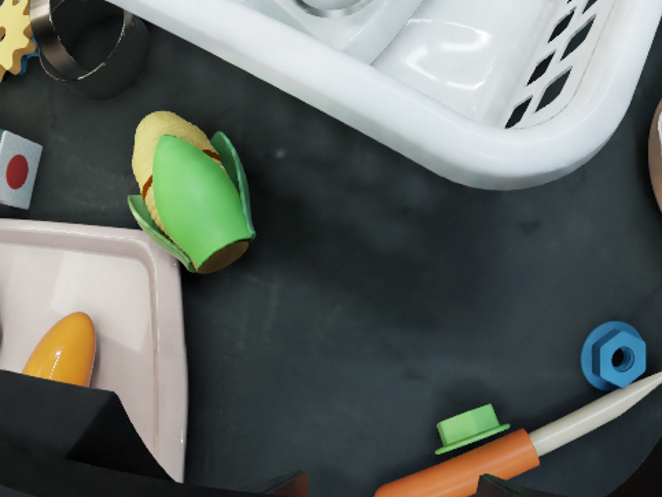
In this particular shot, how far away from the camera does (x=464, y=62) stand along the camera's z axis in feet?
0.794

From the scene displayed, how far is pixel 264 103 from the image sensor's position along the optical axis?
25.7 cm

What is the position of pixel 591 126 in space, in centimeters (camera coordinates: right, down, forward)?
(6.9, -3.2, 12.7)

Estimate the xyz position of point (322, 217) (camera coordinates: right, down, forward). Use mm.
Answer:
(-4, -15, 251)

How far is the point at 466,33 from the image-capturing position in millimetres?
243

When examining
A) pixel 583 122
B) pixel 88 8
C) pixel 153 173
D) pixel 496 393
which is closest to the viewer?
pixel 583 122

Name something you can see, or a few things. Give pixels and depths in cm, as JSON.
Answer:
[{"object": "green leafy toy", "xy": [205, 221], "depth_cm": 21.3}, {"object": "white plastic basket", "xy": [453, 56], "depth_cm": 24.3}]

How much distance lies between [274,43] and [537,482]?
0.751ft

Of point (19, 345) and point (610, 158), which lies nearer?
point (610, 158)

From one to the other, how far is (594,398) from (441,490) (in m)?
0.087

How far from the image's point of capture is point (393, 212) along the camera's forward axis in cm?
24.7

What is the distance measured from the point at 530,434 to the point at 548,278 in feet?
0.246

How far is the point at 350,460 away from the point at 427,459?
1.44 inches

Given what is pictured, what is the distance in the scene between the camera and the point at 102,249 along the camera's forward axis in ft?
0.840

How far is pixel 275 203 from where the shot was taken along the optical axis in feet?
0.831

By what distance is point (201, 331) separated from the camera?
0.254 m

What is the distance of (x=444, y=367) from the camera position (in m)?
0.240

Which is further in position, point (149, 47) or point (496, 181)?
point (149, 47)
